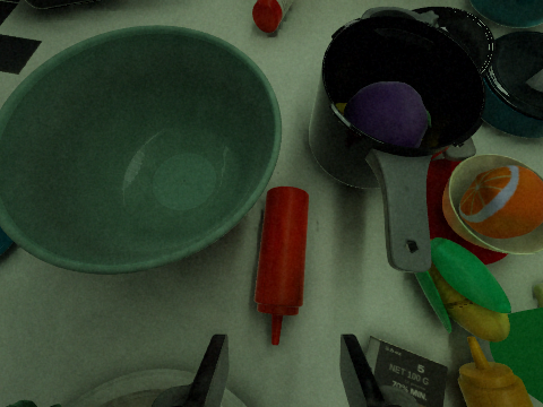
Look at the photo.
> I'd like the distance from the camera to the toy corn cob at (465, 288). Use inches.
6.2 inches
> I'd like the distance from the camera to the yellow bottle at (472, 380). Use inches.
6.2 inches
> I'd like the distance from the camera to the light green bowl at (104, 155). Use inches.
8.1 inches
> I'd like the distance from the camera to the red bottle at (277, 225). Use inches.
7.2 inches
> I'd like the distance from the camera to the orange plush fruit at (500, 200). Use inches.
6.5 inches
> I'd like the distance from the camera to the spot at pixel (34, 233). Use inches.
5.3 inches
